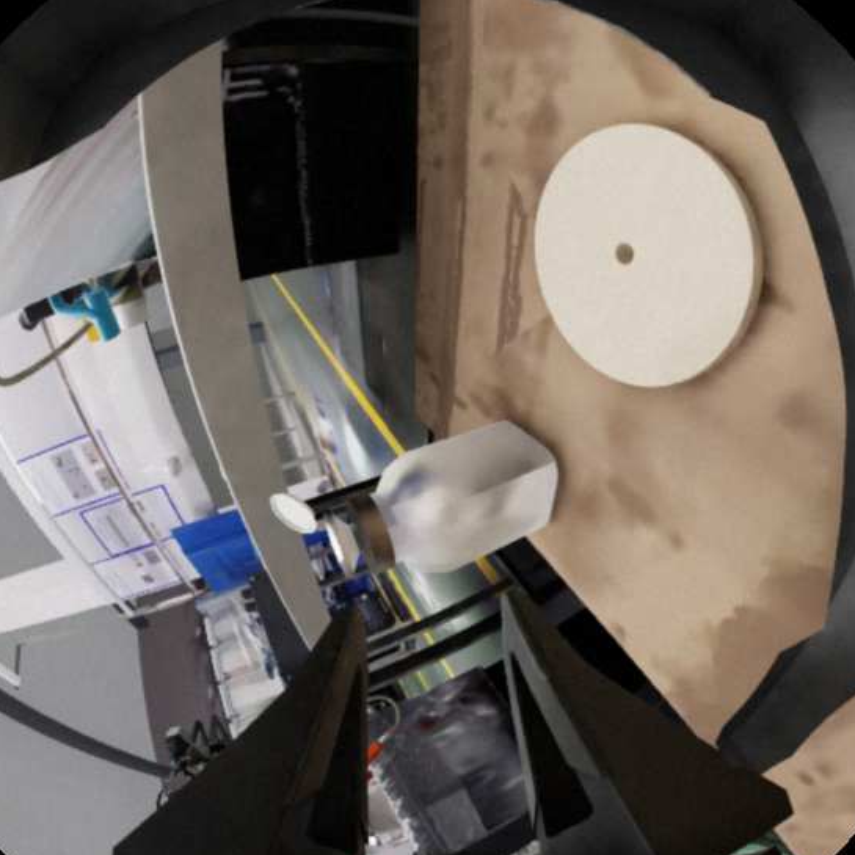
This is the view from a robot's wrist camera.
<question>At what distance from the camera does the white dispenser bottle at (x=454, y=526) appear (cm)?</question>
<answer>18.3</answer>
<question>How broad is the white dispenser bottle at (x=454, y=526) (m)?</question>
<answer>0.065</answer>
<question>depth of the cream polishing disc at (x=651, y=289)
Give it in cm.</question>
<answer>11.5</answer>
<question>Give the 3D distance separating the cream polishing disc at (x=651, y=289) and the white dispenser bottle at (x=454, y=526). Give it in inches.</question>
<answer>5.1</answer>
